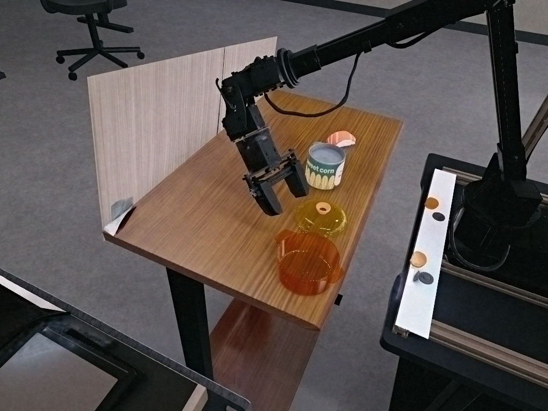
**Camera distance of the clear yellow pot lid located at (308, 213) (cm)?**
56.3 centimetres

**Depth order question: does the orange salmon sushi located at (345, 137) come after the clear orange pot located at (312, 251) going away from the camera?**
yes

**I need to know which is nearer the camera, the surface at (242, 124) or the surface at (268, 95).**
the surface at (242, 124)

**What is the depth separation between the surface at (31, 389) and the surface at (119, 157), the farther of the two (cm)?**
18.0 centimetres

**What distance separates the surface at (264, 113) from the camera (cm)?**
83.7 centimetres

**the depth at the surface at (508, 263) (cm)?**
51.3 centimetres

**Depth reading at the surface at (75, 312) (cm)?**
41.2 centimetres

